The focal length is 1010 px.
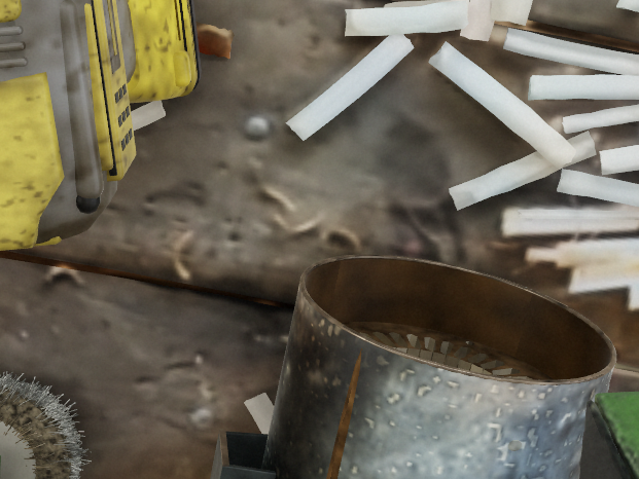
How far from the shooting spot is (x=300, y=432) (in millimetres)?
397

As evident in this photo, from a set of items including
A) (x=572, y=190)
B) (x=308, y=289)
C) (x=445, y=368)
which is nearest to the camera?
(x=445, y=368)

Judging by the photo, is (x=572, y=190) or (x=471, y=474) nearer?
(x=471, y=474)

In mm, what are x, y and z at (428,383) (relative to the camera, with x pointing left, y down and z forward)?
(-39, 52, 361)

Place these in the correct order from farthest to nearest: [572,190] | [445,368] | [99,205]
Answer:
[572,190] → [445,368] → [99,205]

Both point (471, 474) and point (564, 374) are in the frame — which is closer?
point (471, 474)

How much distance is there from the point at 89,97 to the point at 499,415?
20.0 centimetres

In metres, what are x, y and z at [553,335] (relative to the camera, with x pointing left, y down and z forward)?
(-0.107, 0.044, 0.462)

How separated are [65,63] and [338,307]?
260mm

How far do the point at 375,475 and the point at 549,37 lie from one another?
21.4cm

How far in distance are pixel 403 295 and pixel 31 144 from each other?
0.283 meters

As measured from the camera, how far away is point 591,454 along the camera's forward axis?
5.56 inches

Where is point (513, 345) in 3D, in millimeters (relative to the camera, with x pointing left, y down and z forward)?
(-92, 51, 479)

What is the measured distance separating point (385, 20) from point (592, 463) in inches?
12.98

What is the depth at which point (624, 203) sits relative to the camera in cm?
48.1

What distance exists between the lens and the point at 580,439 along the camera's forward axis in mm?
389

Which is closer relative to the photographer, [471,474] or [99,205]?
[99,205]

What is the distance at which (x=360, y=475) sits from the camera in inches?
14.88

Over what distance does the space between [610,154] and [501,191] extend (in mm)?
53

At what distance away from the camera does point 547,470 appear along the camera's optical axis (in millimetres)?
380

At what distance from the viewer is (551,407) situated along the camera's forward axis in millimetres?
369

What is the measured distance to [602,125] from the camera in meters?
0.467

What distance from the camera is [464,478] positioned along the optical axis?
0.369 m
